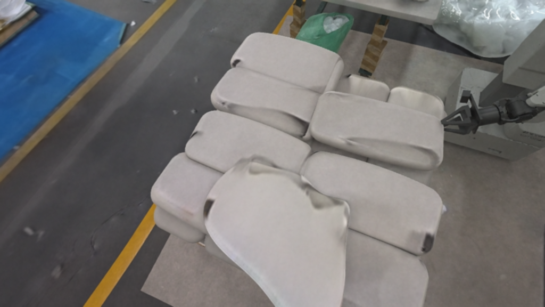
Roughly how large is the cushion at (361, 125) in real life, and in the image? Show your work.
Actual size ≈ 43.5 cm
Opposite edges: (313, 113), (443, 147)
Size in pixels = √((443 − 313)² + (147 − 113)²) = 134 px
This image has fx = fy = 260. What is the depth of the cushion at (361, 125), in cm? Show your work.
Distance = focal length × actual size ÷ size in pixels = 260 × 43.5 ÷ 134 = 84.4 cm
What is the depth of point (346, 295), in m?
0.72
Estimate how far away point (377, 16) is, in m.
2.44
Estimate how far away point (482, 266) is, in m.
1.51
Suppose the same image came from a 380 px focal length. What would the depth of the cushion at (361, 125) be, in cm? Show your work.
Distance = focal length × actual size ÷ size in pixels = 380 × 43.5 ÷ 134 = 123.4 cm
